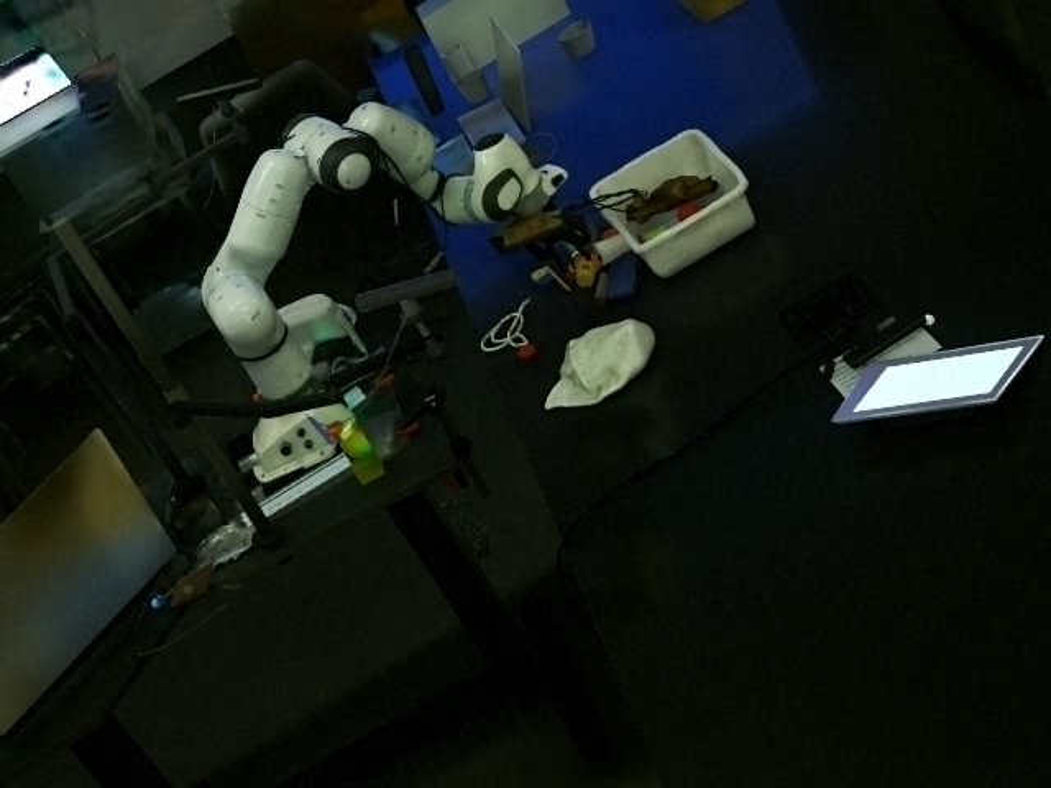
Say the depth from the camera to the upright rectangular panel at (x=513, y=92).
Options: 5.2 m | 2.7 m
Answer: 5.2 m
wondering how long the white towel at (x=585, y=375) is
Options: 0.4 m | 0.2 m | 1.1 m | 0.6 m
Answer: 0.2 m
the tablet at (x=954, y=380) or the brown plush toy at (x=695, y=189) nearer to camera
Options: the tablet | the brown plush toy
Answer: the tablet
